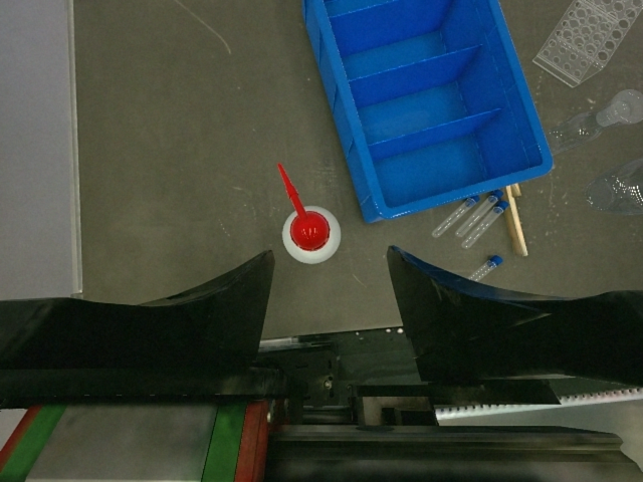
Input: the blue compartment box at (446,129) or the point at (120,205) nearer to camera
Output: The closer one is the blue compartment box at (446,129).
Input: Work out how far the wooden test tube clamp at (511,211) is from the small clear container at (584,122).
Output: The distance is about 126 millimeters.
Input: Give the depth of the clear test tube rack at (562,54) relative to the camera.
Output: Depth: 294 millimeters.
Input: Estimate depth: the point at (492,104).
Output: About 260 millimeters.
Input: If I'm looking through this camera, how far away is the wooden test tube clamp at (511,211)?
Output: 295 millimeters, roughly.
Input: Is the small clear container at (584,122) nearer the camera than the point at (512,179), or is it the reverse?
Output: Should be the point at (512,179).
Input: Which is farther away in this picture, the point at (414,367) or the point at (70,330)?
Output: The point at (414,367) is more distant.
